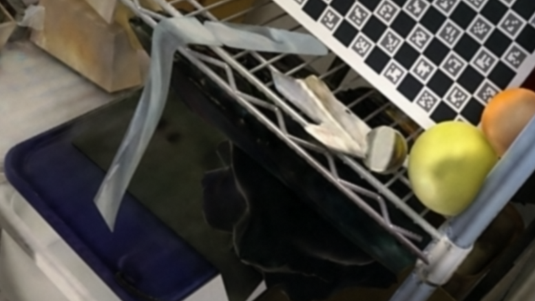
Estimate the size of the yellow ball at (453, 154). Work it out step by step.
Physical size ≈ 7.9 cm
Edge pixels: (422, 203), (473, 126)
Size in the image = √((473 − 422)² + (203 − 126)²) = 92 px
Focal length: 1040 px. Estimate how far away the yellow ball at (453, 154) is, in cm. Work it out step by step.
Distance = focal length × physical size / size in the image = 1040 × 7.9 / 92 = 89.3 cm
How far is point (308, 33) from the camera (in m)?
2.256
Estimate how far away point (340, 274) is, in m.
1.225
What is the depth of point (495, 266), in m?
1.823
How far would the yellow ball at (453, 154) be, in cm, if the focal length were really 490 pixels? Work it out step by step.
Distance = focal length × physical size / size in the image = 490 × 7.9 / 92 = 42.1 cm
